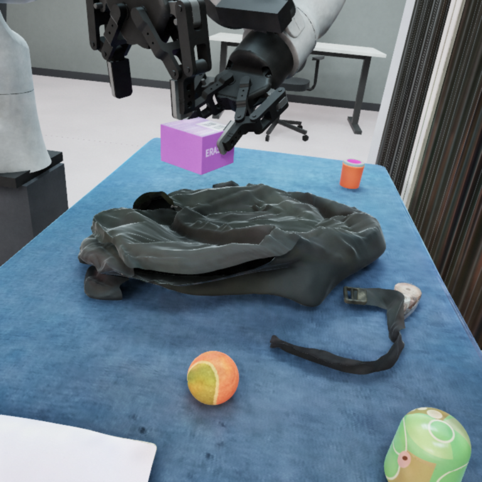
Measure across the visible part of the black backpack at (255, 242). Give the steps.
Actual size ≈ 40.6 cm
Edge pixels: (85, 237), (385, 247)
Size in the image = sqrt((385 - 85)^2 + (247 - 237)^2) = 300 px
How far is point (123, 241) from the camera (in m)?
0.512
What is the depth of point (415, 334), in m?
0.540
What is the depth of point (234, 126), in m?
0.544
